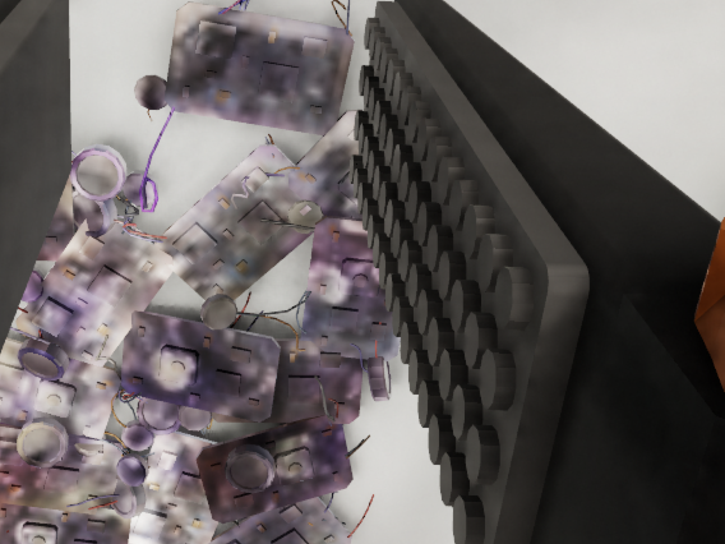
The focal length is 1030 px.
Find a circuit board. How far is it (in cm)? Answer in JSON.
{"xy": [220, 46], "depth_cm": 14.1}
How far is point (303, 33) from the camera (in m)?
0.141
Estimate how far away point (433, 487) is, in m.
0.178
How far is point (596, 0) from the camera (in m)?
0.142
